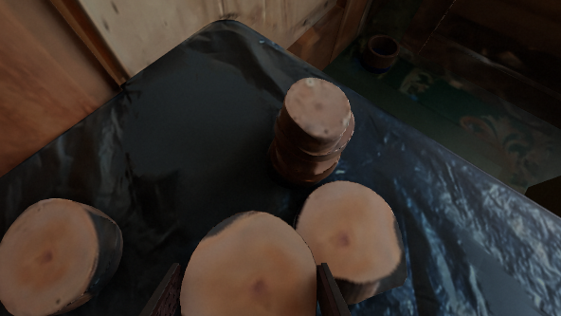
Which one's closer to the fingers, the large wooden disc at x=72, y=261 or the small wooden disc at x=313, y=175?
A. the small wooden disc
B. the large wooden disc
=> A.
